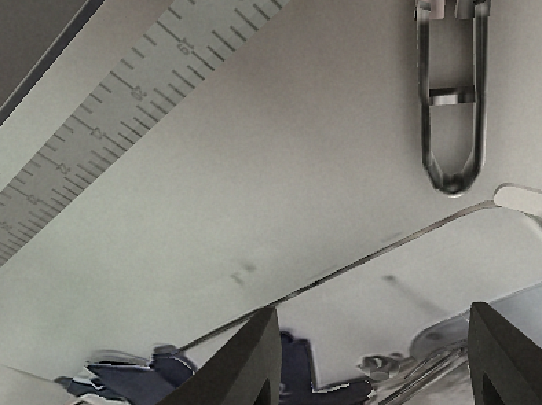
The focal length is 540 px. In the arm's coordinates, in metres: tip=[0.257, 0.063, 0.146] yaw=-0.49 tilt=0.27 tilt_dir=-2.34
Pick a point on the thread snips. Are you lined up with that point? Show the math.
Thread snips: at (427, 4)
Going straight down, the gripper lands at: (384, 118)
Gap right in the picture ≈ 0.011 m
Gap up in the picture ≈ 0.039 m
Picture right, in the arm's axes = (cos(yaw), sin(yaw)) = (cos(-0.49), sin(-0.49)) = (0.882, -0.471)
Picture up, in the arm's axes = (-sin(yaw), cos(yaw)) = (0.471, 0.882)
Move = gap right × picture right + gap up × picture up = 0.011 × (0.882, -0.471) + 0.039 × (0.471, 0.882) = (0.028, 0.029) m
New position = tip + move = (0.257, 0.063) + (0.028, 0.029) = (0.285, 0.092) m
Distance to move = √(0.028² + 0.029²) = 0.040 m
Lined up (within 0.02 m)? 0.040 ≥ 0.02, so no
